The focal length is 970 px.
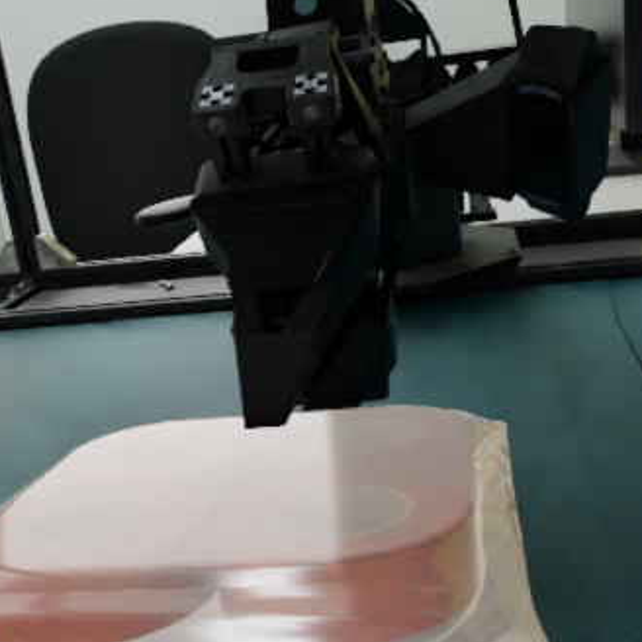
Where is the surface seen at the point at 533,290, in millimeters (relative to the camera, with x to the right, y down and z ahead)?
(144, -20, 663)

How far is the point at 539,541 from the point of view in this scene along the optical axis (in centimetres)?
35.1

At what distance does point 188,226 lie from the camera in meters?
2.136

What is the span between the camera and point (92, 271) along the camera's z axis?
2.871ft

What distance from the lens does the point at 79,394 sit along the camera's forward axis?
1.879ft

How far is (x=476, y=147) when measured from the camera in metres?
0.388

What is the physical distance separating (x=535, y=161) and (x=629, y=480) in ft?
0.433

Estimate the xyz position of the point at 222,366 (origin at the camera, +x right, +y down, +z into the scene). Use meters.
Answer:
(-0.060, 0.028, 0.590)

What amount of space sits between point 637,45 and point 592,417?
611mm

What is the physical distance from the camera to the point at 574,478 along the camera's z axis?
395 mm

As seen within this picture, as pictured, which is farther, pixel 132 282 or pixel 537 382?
pixel 132 282

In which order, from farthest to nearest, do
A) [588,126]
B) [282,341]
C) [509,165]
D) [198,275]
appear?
1. [198,275]
2. [509,165]
3. [588,126]
4. [282,341]

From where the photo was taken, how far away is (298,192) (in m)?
0.319

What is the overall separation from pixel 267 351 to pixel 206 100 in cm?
8.1

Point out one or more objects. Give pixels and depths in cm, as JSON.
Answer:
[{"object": "clear zip bag", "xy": [341, 570], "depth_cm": 18.5}]

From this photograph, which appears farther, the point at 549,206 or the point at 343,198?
the point at 549,206

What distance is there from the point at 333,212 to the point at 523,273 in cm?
37.7

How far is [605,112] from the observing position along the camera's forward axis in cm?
37.9
